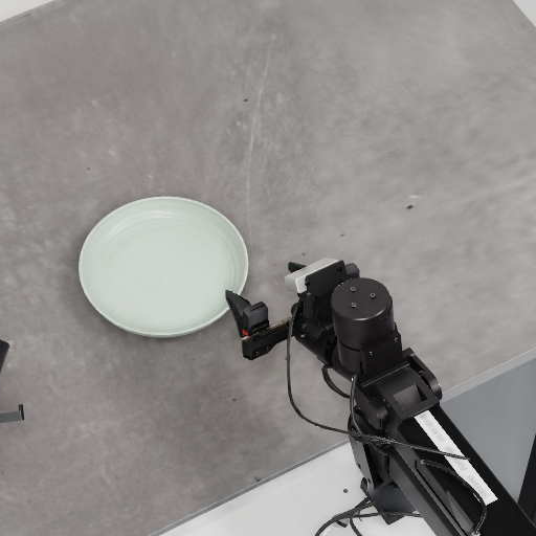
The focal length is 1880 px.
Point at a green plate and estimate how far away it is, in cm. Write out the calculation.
Pixel: (153, 272)
Edge pixels: (78, 266), (248, 266)
Apparent span = 248 − 78 = 170 px
True span ≈ 20.0 cm
Depth = focal length × true span / apparent span = 1880 × 20.0 / 170 = 221.2 cm
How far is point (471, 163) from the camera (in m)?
2.31
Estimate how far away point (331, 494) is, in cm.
205.7
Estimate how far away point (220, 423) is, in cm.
211.9
